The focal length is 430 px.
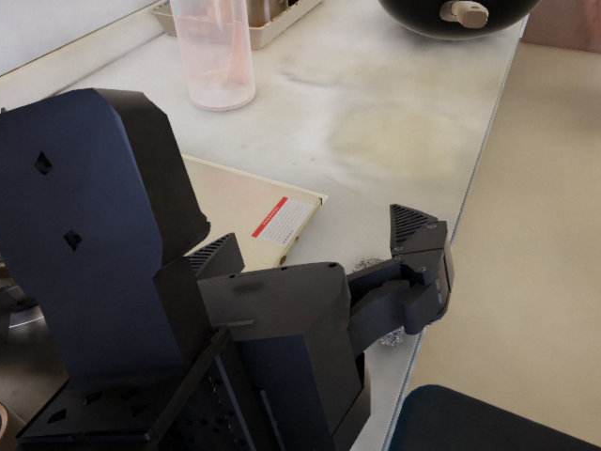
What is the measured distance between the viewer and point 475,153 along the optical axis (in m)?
0.544

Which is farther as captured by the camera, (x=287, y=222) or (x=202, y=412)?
(x=287, y=222)

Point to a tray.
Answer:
(255, 39)

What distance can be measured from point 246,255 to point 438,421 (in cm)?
53.8

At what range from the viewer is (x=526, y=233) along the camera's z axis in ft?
4.890

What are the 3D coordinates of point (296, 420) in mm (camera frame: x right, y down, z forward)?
(-1, 66, 146)

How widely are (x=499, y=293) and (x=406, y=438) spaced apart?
0.740 m

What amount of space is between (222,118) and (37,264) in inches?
21.02

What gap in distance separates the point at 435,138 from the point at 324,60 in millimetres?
284

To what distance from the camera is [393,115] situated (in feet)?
2.020

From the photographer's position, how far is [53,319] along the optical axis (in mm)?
117

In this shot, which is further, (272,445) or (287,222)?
(287,222)

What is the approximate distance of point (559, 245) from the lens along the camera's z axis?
56.94 inches

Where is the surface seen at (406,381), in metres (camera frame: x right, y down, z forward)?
(0.082, 0.121, 0.334)

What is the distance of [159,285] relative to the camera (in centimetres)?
10.9

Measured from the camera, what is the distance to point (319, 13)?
919 mm

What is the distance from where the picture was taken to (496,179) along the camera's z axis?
5.586 feet

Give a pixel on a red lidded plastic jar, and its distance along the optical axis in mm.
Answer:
[216, 60], 582 mm

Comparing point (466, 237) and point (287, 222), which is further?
point (466, 237)
